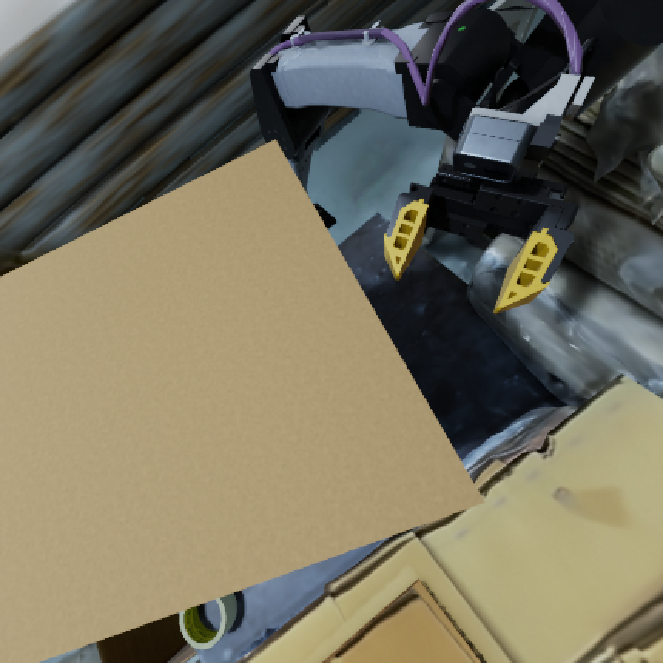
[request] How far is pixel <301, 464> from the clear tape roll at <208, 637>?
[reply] 64.6 centimeters
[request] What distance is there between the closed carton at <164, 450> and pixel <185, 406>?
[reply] 3.3 centimeters
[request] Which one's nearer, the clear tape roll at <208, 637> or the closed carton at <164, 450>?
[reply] the closed carton
